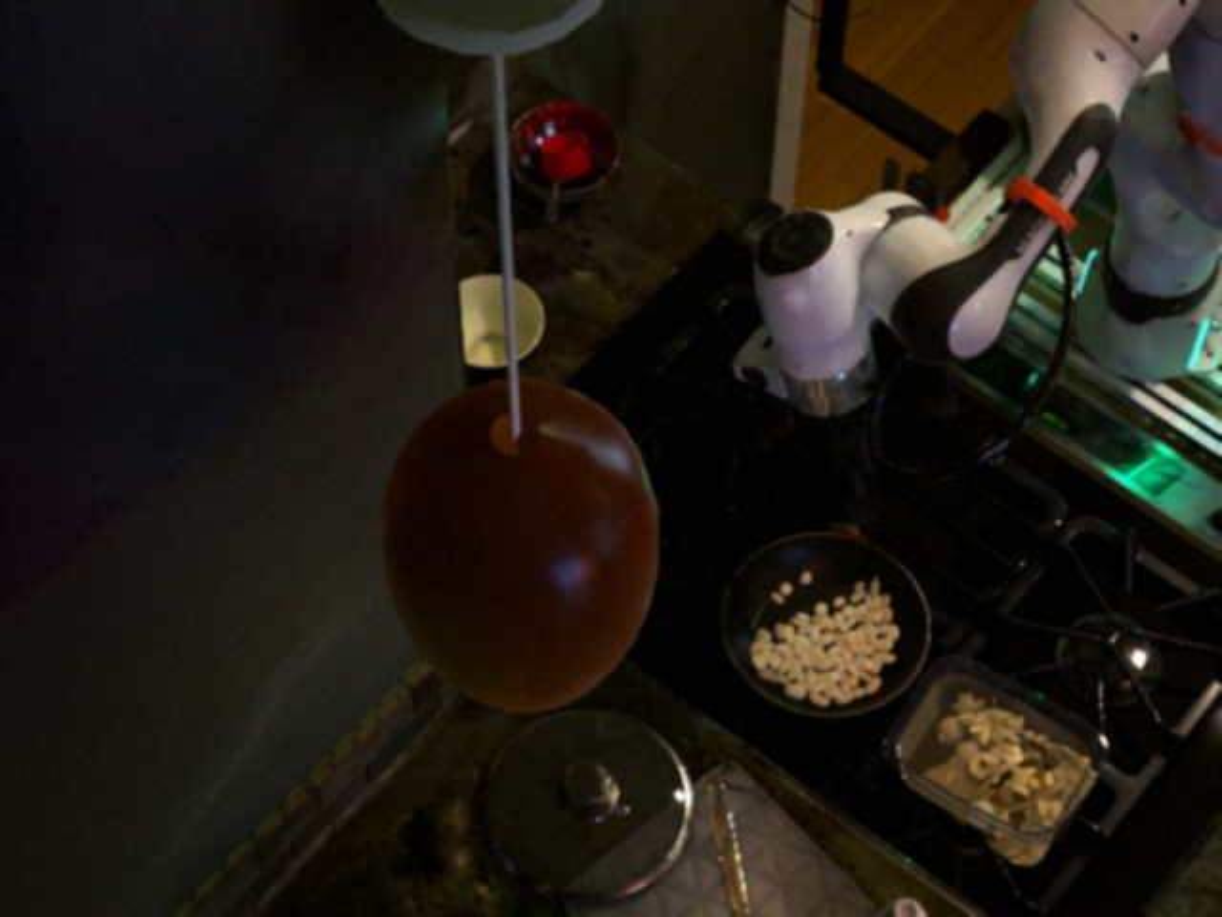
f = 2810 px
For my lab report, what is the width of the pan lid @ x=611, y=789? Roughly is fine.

about 0.2 m

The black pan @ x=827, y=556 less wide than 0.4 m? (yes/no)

yes

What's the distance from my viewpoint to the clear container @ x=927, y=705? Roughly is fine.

about 2.7 m

